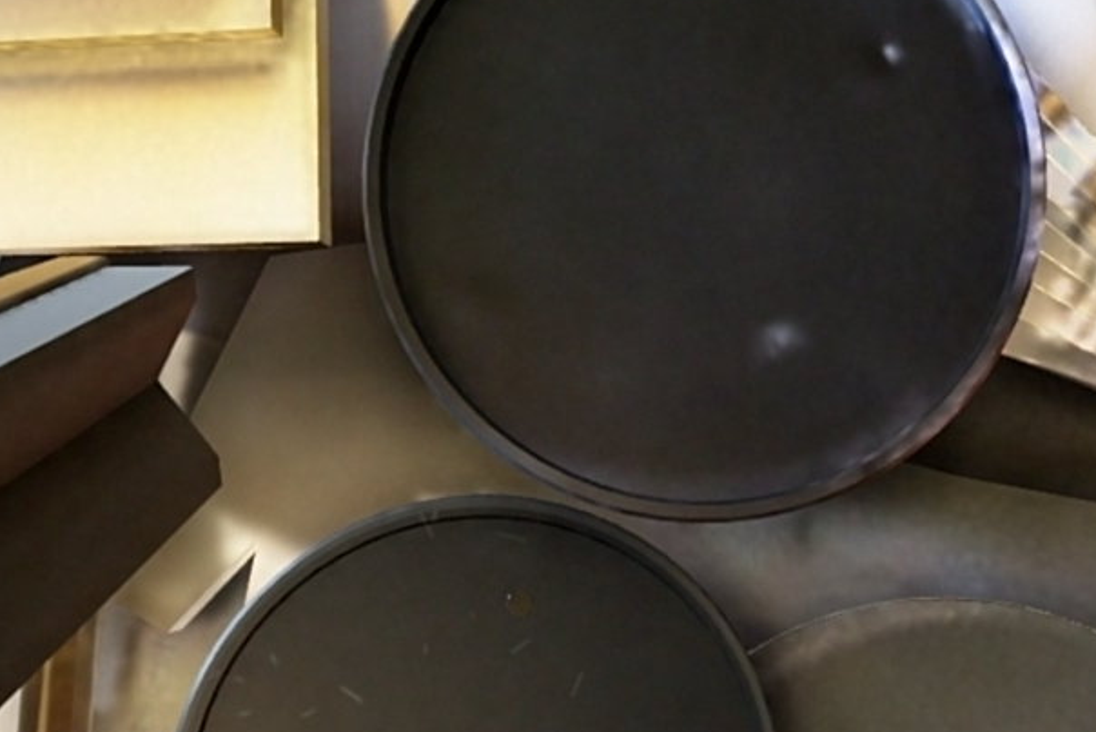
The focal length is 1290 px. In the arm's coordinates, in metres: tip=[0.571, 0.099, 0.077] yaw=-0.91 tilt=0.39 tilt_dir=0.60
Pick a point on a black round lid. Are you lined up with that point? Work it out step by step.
Black round lid: pixel (688, 140)
Where the gripper would land: (711, 347)
Error right in the picture ≈ -0.002 m
Error up in the picture ≈ 0.023 m
Picture right, in the arm's axes = (cos(yaw), sin(yaw)) = (cos(-0.91), sin(-0.91)) = (0.614, -0.790)
Picture up, in the arm's axes = (-sin(yaw), cos(yaw)) = (0.790, 0.614)
Move = error right * picture right + error up * picture up = -0.002 * (0.614, -0.790) + 0.023 * (0.790, 0.614) = (0.017, 0.016) m
Goal = tip + move = (0.571, 0.099) + (0.017, 0.016) = (0.588, 0.115) m
Distance to move = sqrt(0.017^2 + 0.016^2) = 0.023 m
Lined up (within 0.02 m)? 0.023 >= 0.02, so no
